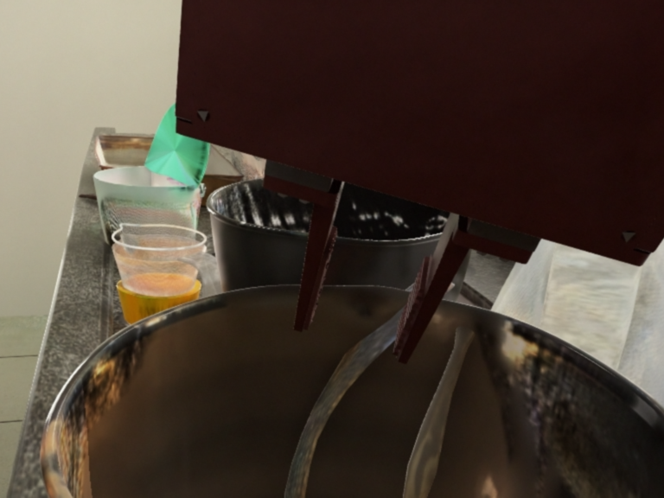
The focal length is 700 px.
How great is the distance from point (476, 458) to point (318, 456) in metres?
0.083

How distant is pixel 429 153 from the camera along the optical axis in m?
0.220

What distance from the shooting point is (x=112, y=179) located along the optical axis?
0.971 m

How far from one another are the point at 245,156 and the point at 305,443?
0.937m

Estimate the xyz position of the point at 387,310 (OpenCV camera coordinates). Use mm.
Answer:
(29, 32, 366)

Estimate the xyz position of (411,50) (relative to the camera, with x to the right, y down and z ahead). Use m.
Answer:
(0.022, -0.057, 0.200)

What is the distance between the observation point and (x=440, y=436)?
32.7 cm

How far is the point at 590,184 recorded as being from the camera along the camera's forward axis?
216 millimetres

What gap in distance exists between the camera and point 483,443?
35.5 cm

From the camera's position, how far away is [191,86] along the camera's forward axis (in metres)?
0.221

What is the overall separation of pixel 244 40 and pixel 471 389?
0.220 meters

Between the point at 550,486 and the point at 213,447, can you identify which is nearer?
the point at 550,486

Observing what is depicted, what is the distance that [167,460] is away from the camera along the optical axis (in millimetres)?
330

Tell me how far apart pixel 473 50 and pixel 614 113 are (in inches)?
1.72

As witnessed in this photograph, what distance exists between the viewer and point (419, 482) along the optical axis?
0.318 meters

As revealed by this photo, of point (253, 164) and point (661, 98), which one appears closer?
point (661, 98)

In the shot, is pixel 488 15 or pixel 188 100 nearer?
pixel 488 15

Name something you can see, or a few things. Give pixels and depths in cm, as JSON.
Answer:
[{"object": "utensil", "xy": [353, 367], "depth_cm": 36.0}, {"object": "spoon", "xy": [431, 427], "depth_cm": 33.0}, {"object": "clear measuring cup", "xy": [159, 258], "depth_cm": 76.0}]
